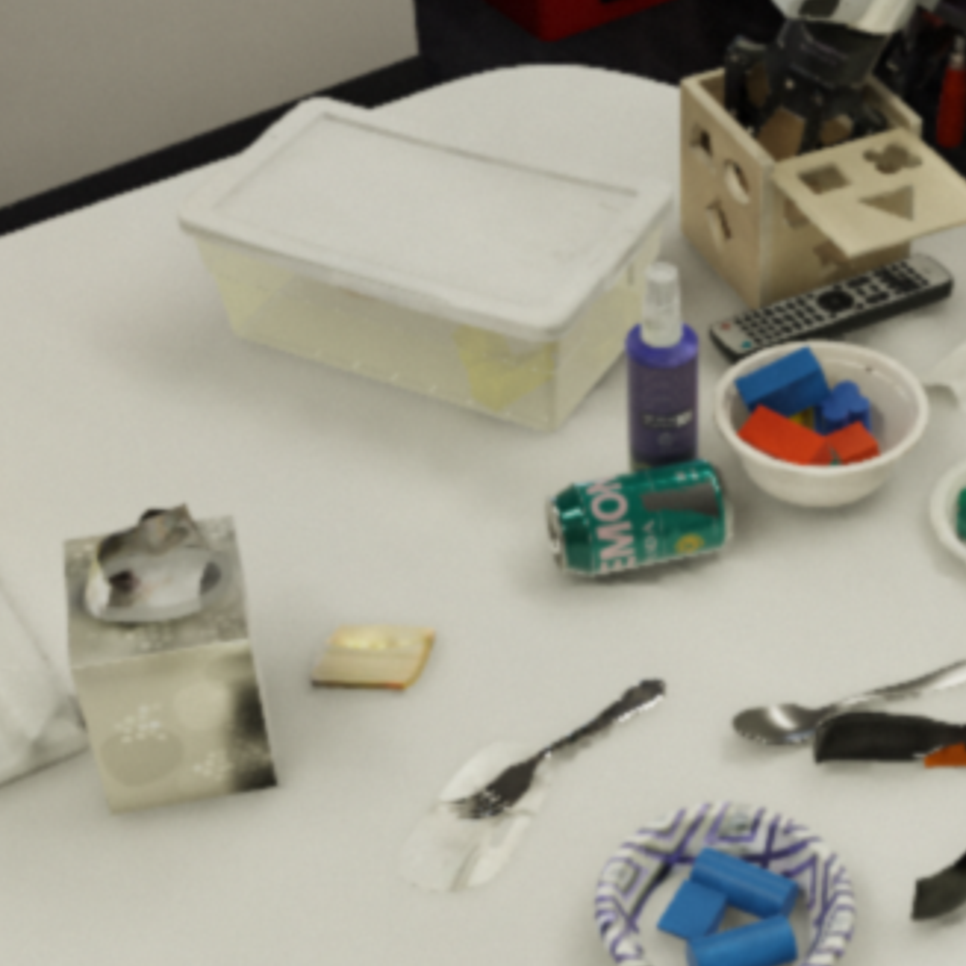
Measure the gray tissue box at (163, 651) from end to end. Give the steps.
Actual span ≈ 18.1 cm
Opposite edges: (140, 518), (189, 800)
Span in the image = √((189 - 140)² + (800 - 518)²) = 286 px
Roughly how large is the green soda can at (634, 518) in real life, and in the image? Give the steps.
Actual span ≈ 13.3 cm
Opposite edges: (548, 535), (730, 500)
Span in the image = √((730 - 548)² + (535 - 500)²) = 185 px
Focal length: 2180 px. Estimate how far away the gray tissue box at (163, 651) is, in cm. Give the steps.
Distance from the camera = focal length × actual span / span in the image = 2180 × 18.1 / 286 = 138.0 cm
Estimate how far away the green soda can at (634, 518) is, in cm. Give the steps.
Distance from the camera = focal length × actual span / span in the image = 2180 × 13.3 / 185 = 156.7 cm
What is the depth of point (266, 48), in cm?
314.4
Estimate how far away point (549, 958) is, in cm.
128.6
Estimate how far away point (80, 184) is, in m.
3.07
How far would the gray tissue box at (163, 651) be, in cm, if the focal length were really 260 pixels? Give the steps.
Distance from the camera = focal length × actual span / span in the image = 260 × 18.1 / 286 = 16.5 cm
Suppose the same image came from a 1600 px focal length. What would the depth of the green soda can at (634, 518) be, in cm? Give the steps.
Distance from the camera = focal length × actual span / span in the image = 1600 × 13.3 / 185 = 115.0 cm
